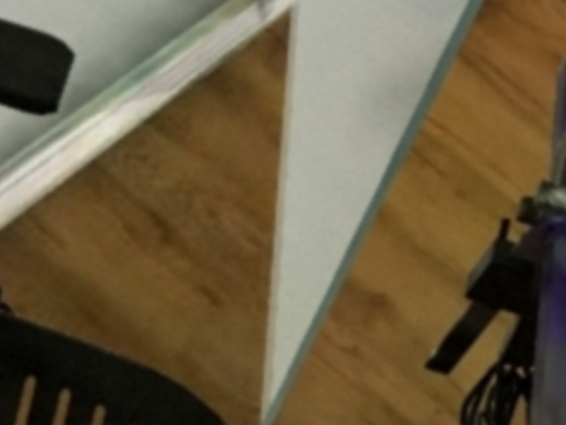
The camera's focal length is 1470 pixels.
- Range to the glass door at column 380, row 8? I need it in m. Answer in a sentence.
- Its depth is about 1.31 m.
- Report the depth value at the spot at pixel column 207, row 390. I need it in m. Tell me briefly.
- About 1.60 m from the camera.
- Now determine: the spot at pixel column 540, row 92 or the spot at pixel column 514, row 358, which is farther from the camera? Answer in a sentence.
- The spot at pixel column 540, row 92 is further.
